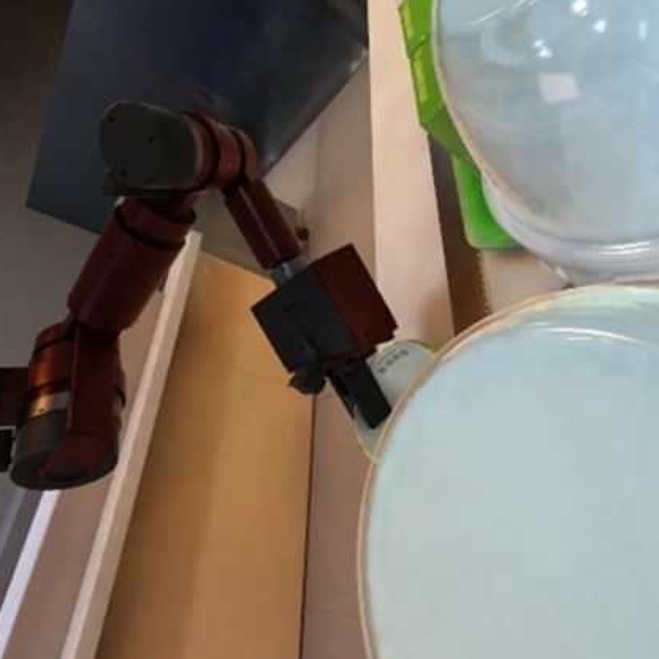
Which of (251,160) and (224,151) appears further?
(251,160)

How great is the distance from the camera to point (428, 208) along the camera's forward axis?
20.35 inches

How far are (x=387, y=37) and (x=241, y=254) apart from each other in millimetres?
1540

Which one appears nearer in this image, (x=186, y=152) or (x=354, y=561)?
(x=186, y=152)

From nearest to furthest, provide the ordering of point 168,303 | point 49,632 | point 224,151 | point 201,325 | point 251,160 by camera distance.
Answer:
1. point 224,151
2. point 251,160
3. point 49,632
4. point 168,303
5. point 201,325

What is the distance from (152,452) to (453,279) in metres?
1.458

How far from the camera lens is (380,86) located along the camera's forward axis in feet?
2.414

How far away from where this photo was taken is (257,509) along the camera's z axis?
5.388ft

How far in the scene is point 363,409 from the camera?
0.376 metres

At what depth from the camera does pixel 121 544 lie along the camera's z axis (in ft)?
4.076

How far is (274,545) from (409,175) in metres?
1.534

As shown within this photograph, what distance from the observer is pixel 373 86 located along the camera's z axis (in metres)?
0.763

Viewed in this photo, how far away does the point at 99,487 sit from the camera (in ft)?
4.482

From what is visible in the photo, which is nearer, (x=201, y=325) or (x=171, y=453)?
(x=171, y=453)

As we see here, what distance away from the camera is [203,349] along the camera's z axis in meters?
1.720

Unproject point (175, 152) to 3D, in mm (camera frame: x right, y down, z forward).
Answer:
(-107, -124, 279)

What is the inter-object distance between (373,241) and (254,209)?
1712mm

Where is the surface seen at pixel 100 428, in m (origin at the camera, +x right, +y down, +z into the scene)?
(-0.190, 0.081, 0.359)

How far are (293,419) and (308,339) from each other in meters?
1.572

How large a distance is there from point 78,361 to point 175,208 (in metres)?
0.168

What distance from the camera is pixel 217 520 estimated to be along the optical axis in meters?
1.541

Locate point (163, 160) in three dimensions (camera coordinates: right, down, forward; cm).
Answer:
(-11.2, -11.6, 27.4)

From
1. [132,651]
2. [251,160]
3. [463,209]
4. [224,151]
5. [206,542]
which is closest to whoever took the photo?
[463,209]
